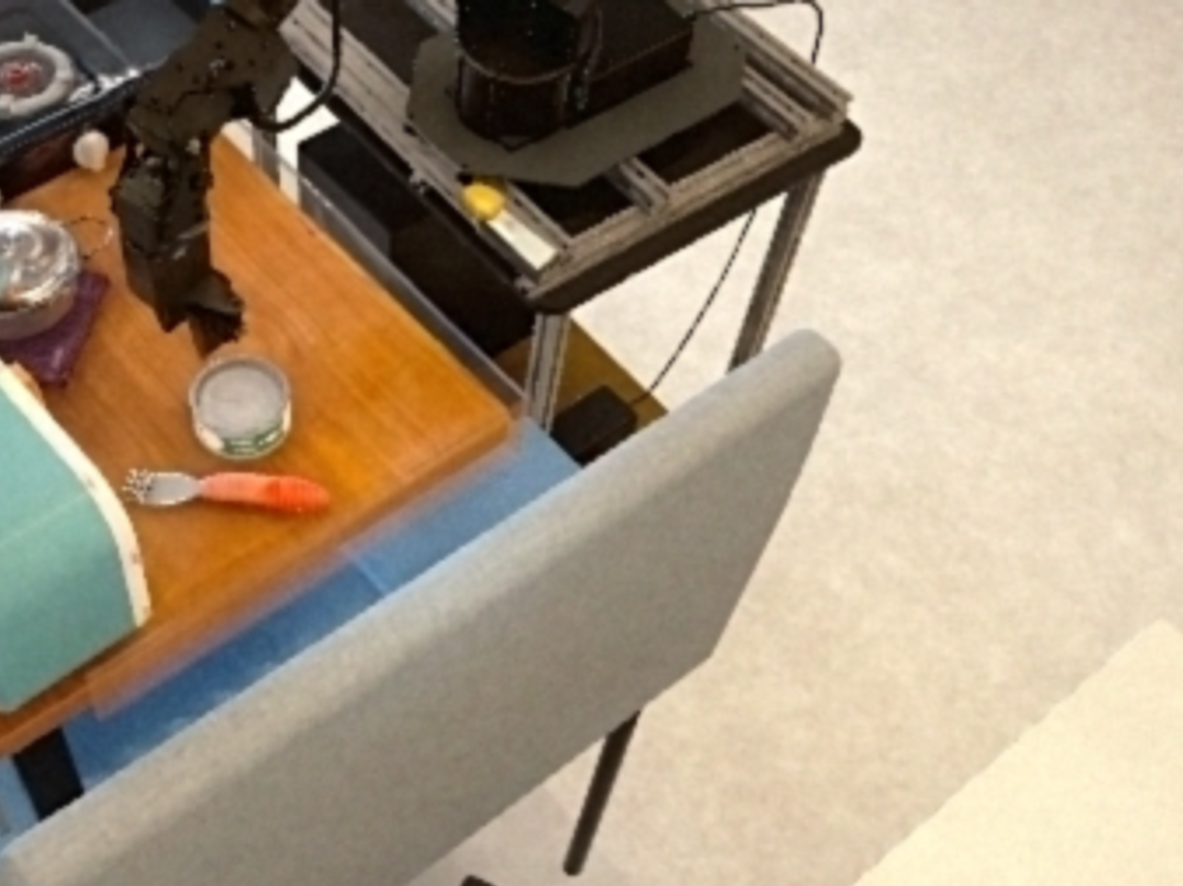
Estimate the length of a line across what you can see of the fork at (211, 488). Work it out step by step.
True size ≈ 12.8 cm
Edges: (136, 485), (328, 494)
Apparent size = √((328 − 136)² + (494 − 485)²) = 192 px
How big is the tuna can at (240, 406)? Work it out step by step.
True size ≈ 6.6 cm
Edges: (192, 406), (289, 406)
Apparent size = 289 − 192 = 97 px
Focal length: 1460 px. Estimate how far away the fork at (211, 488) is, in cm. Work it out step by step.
Depth = focal length × true size / apparent size = 1460 × 12.8 / 192 = 97.3 cm
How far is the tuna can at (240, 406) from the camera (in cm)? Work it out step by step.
Depth = focal length × true size / apparent size = 1460 × 6.6 / 97 = 99.3 cm
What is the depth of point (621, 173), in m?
1.15
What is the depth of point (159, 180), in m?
0.81
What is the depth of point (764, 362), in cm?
88.4
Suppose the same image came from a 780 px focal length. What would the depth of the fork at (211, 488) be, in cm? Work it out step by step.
Depth = focal length × true size / apparent size = 780 × 12.8 / 192 = 52.0 cm
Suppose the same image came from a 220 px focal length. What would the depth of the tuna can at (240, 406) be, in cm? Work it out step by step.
Depth = focal length × true size / apparent size = 220 × 6.6 / 97 = 15.0 cm
